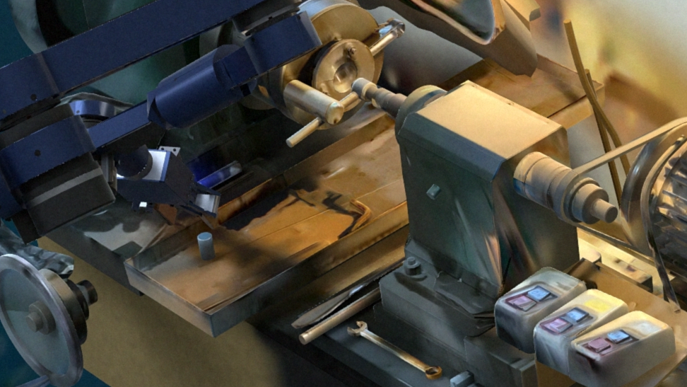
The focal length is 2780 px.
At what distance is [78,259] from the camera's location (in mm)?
3769

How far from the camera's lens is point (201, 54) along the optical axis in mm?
3501

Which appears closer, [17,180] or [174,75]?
[17,180]

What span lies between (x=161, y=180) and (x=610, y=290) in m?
0.550

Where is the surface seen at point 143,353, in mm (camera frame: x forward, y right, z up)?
(3741, -269, -215)

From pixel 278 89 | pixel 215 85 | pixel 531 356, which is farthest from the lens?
pixel 278 89

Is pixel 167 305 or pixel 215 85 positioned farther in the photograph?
pixel 167 305

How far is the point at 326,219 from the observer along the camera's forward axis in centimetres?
353.7

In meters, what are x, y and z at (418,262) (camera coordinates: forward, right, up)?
(3.330, 0.090, -0.083)

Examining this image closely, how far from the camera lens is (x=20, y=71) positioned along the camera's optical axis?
2748 millimetres

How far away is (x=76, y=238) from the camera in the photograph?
11.765ft

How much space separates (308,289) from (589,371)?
0.585 metres

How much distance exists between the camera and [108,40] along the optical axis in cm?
280.2

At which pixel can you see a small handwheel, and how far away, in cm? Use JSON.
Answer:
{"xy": [26, 299], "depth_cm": 359.0}

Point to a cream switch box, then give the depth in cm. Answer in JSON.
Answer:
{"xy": [644, 355], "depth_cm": 301.2}

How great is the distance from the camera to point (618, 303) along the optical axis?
3.058m

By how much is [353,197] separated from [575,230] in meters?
0.389

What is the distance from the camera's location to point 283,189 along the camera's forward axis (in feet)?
11.841

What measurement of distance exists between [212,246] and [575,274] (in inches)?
21.17
